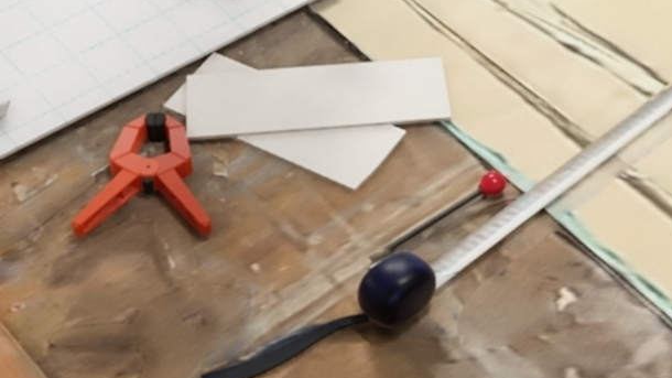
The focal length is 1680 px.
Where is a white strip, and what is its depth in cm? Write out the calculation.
Pixel: (376, 94)
Opposite edges: (187, 108), (446, 88)
Size in the image = √((446 - 187)² + (108 - 88)²) = 260 px
True size ≈ 24.6 cm
Depth = focal length × true size / size in the image = 1680 × 24.6 / 260 = 159.0 cm
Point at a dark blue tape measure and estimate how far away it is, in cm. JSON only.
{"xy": [408, 289], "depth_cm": 140.0}
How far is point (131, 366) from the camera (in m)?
1.393
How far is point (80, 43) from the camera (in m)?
1.635
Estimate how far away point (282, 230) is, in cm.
150.5
